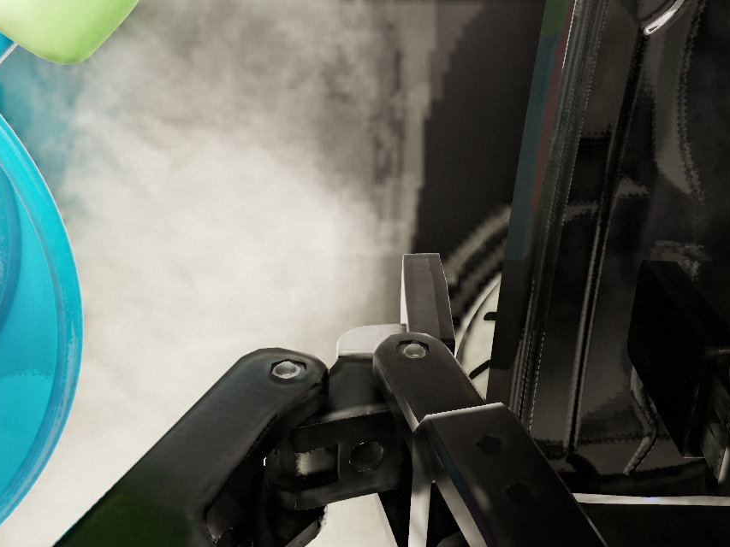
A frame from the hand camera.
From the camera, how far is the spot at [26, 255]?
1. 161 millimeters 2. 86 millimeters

1

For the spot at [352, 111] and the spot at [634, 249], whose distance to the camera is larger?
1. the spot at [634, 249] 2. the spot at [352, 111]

1

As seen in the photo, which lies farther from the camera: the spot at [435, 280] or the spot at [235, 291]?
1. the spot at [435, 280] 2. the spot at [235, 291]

2

